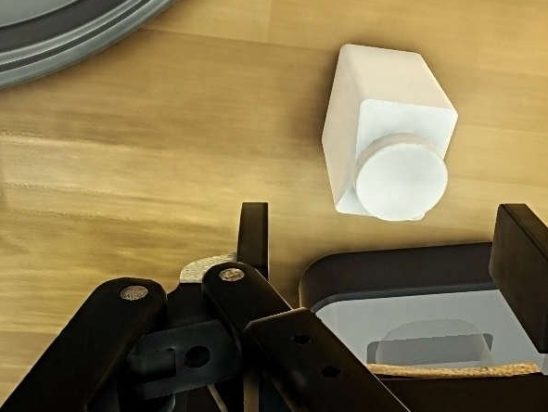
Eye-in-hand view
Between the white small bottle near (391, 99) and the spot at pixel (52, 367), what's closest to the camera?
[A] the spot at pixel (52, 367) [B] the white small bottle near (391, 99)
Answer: A
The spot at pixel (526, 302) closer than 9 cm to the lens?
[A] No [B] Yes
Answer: A
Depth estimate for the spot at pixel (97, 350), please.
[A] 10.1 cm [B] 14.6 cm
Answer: A
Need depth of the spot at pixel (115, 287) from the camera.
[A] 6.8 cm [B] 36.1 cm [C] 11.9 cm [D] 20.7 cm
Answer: C
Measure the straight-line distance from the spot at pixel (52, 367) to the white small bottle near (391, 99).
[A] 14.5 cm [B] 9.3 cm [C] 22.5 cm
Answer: A
